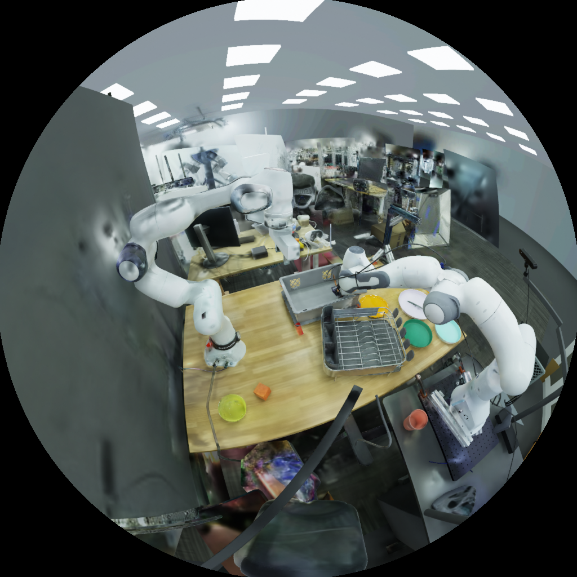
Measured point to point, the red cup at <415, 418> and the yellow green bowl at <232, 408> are 74.8 cm apart.
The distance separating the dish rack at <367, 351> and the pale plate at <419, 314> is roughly 43.8 cm.
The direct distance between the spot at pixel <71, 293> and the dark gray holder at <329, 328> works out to 100.6 cm.
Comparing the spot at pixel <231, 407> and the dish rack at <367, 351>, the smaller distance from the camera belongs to the spot at pixel <231, 407>.
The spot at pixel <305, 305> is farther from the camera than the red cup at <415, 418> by 58.5 cm.
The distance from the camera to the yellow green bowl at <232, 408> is 72.6 cm.
